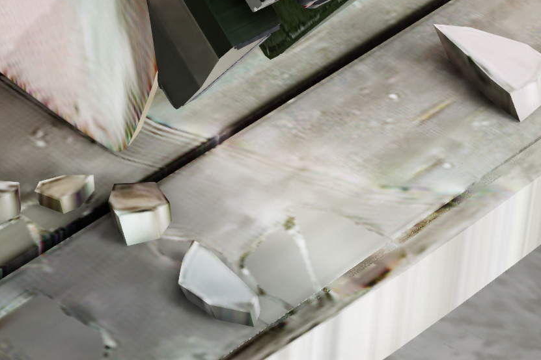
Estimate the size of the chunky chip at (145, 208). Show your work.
Actual size: about 2.3 cm
Opposite edges: (112, 216), (169, 203)
Size in the image = sqrt((169 - 112)^2 + (216 - 203)^2) = 58 px
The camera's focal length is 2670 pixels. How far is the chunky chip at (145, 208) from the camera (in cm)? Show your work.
Depth = focal length * actual size / size in the image = 2670 * 2.3 / 58 = 105.9 cm
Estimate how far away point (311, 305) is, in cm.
99.3
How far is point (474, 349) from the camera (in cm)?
196.3
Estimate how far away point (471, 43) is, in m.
1.112
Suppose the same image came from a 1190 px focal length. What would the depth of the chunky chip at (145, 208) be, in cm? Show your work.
Depth = focal length * actual size / size in the image = 1190 * 2.3 / 58 = 47.2 cm
